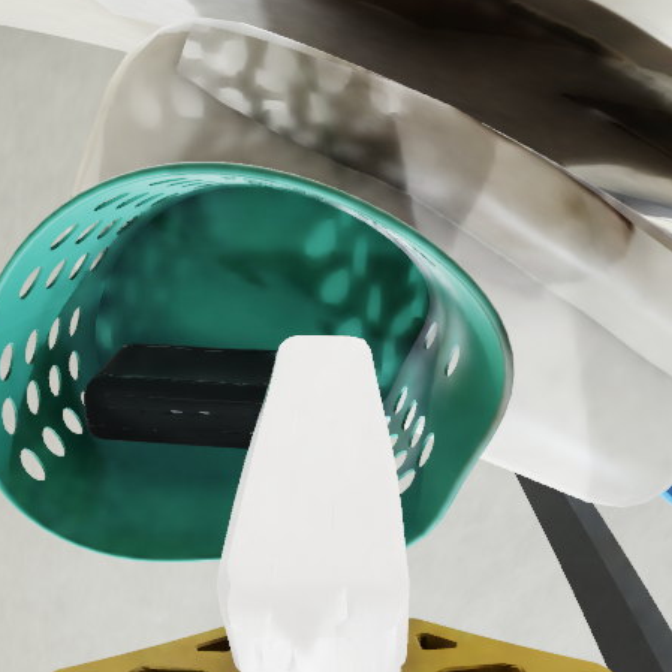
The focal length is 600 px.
Prompt: How much distance separates the camera from the green plastic basket at (250, 274)?
(A) 71 mm
(B) 144 mm
(C) 291 mm
Response: (C)

Prompt: Is it the case that the black rounded block at (225, 401) lies farther from the camera than the spot at (567, 295)?
(A) Yes
(B) No
Response: (B)

Prompt: Report the depth value at the spot at (142, 536).
(A) 492 mm
(B) 234 mm
Response: (B)

Prompt: What's the distance to the spot at (265, 564) from the camera position?
(A) 101 mm
(B) 162 mm
(C) 63 mm
(D) 260 mm
Response: (C)

Prompt: camera to the spot at (602, 559) distance pls
(A) 311 mm
(B) 221 mm
(C) 156 mm
(D) 439 mm
Response: (D)

Prompt: What's the distance between the green plastic basket at (250, 274) and the black rounded block at (225, 401)?
(A) 37 mm
(B) 19 mm
(C) 9 mm
(D) 75 mm
Response: (D)

